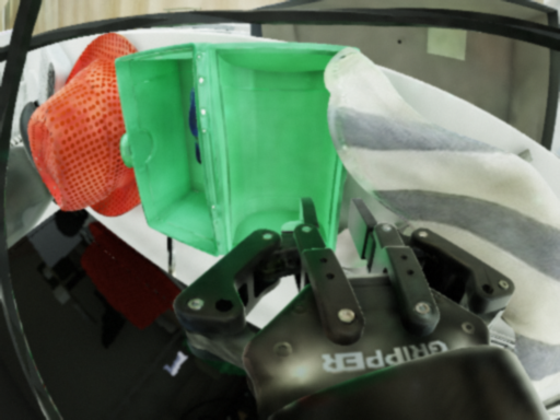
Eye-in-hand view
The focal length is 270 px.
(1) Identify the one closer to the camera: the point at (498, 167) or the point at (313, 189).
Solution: point at (498, 167)
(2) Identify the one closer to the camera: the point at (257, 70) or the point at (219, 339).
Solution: point at (219, 339)
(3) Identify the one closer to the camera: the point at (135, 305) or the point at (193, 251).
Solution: point at (135, 305)
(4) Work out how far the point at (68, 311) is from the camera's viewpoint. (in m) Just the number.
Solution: 0.226
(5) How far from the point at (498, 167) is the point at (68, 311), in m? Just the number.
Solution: 0.390
